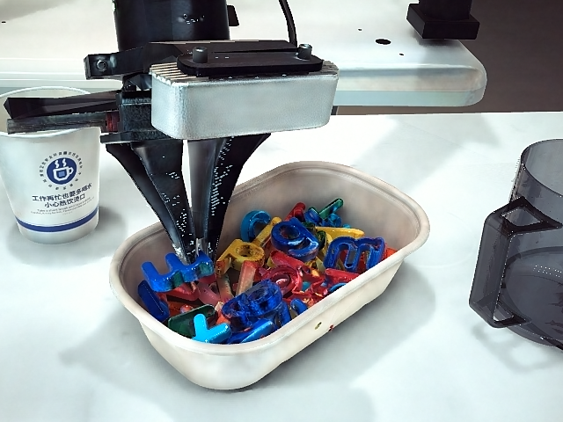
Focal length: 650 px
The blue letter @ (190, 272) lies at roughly 32.5 centimeters from the camera.
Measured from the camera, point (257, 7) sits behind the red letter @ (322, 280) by 50.5 centimeters.
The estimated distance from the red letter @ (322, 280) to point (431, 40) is 52.7 centimeters.
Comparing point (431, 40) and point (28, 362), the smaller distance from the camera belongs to point (28, 362).
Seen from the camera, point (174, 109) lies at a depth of 23.5 centimeters.
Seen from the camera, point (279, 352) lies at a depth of 32.6 centimeters.
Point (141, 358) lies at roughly 34.8 centimeters from the camera.
